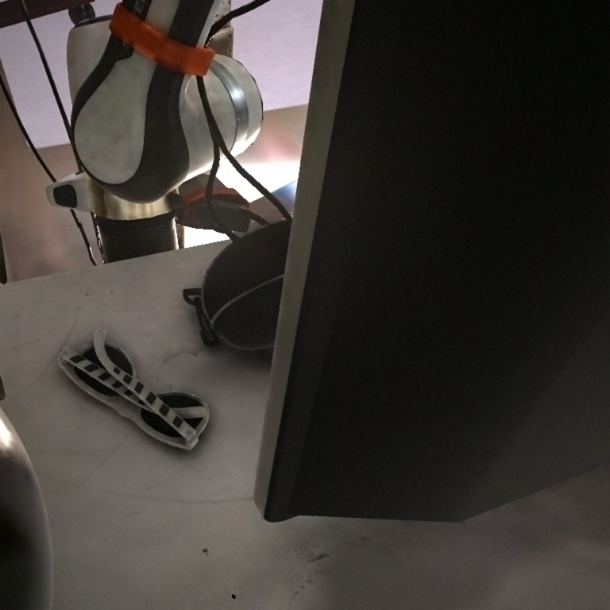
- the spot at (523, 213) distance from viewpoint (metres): 0.236
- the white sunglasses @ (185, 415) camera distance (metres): 0.509
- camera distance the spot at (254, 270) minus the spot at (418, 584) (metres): 0.136
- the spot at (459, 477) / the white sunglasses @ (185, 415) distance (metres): 0.206
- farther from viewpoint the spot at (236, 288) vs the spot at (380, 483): spot at (236, 288)
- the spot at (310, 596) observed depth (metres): 0.455
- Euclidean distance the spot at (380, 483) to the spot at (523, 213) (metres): 0.207
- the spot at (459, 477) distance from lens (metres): 0.387
